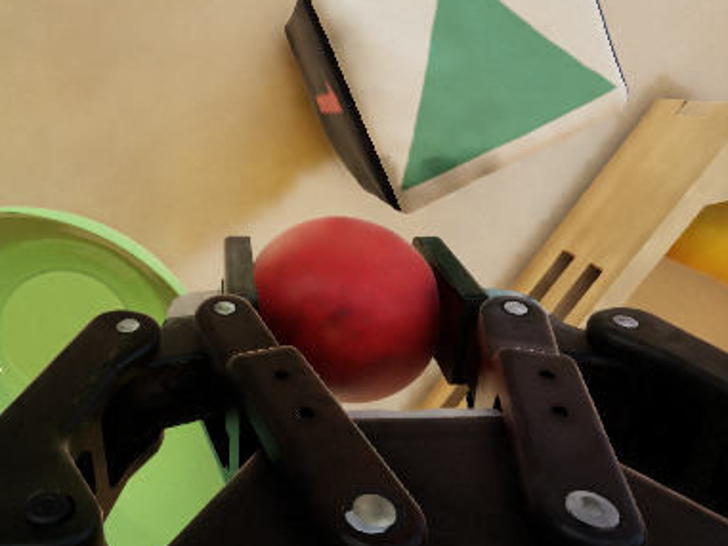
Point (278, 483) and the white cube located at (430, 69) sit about 14 cm from each other.
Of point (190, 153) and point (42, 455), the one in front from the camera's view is point (42, 455).
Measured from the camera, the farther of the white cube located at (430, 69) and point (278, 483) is the white cube located at (430, 69).
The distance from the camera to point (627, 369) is 13 cm.
